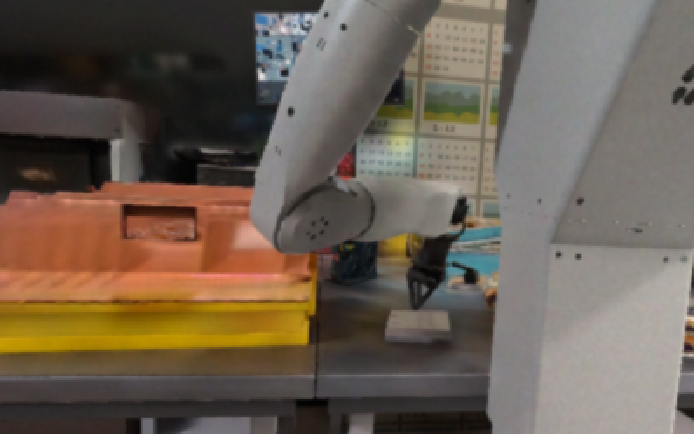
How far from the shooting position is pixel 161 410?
866mm

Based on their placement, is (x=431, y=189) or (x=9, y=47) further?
(x=9, y=47)

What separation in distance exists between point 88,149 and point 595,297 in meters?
1.807

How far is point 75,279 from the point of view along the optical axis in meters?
0.950

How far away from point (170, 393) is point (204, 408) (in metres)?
0.057

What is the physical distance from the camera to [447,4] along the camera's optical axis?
2017 mm

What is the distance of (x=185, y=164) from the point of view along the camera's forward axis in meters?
2.275

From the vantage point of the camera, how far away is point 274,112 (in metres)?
2.272

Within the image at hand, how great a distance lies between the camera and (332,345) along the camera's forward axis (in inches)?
39.59

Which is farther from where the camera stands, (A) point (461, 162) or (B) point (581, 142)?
(A) point (461, 162)

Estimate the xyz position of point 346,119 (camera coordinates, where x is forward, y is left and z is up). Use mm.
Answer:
(662, -2, 113)

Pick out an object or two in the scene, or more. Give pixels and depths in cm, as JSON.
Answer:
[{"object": "pale rectangular packet", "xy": [433, 321], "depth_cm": 113.5}, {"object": "pink plastic crate", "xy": [37, 246], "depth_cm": 93.6}]

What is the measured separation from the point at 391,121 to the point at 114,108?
89.5cm

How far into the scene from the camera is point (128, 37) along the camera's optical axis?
222.7cm

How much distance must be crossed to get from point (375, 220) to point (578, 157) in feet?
1.294

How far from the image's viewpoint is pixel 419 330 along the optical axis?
3.526 ft

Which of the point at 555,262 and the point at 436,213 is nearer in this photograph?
the point at 555,262

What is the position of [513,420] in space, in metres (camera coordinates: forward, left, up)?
(0.639, -0.201, -0.245)
